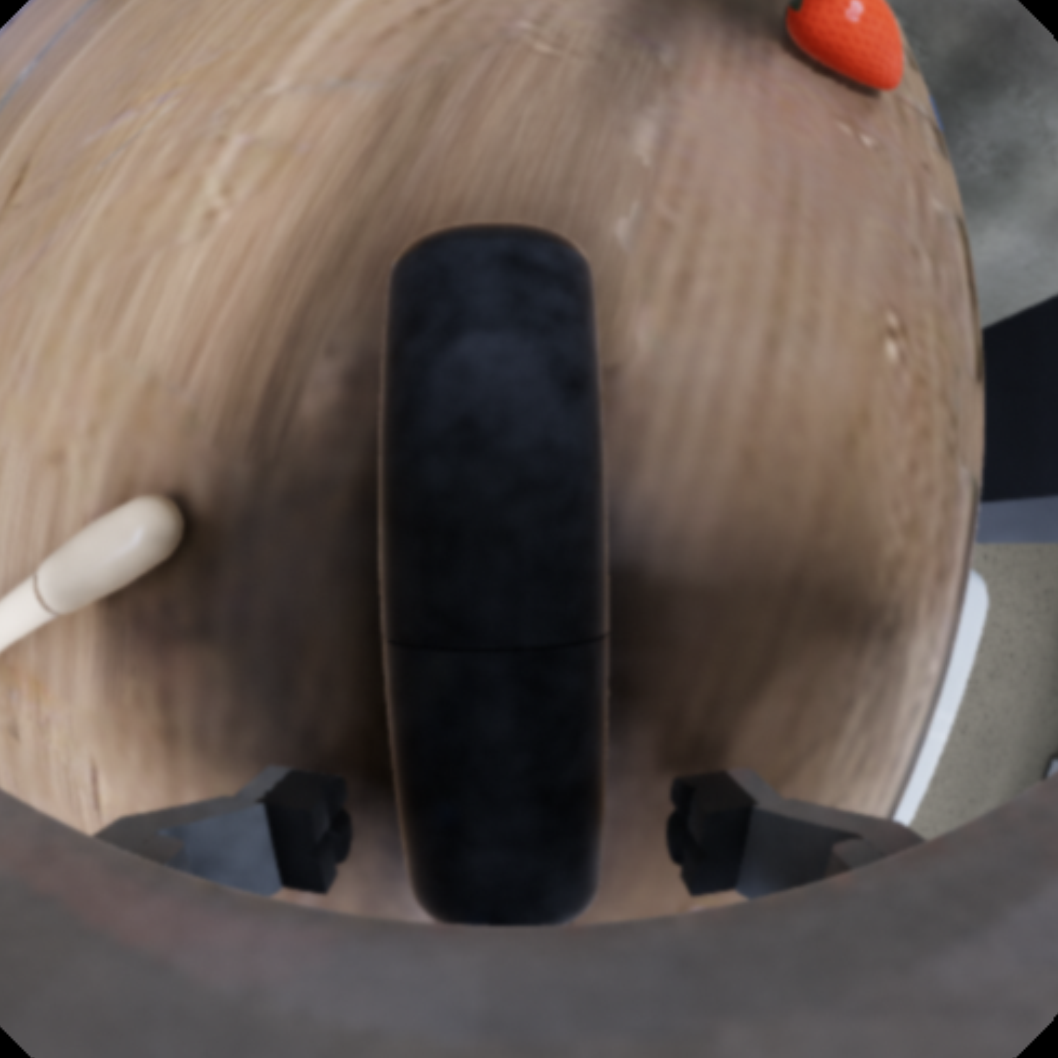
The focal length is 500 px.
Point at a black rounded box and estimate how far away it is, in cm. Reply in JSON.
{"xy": [453, 308], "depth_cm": 7.5}
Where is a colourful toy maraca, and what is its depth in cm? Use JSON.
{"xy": [122, 550], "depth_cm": 7.7}
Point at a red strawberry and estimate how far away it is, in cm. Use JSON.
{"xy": [853, 70], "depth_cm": 9.1}
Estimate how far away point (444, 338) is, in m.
0.075
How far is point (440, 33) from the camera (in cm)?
9.7
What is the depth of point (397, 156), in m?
0.096
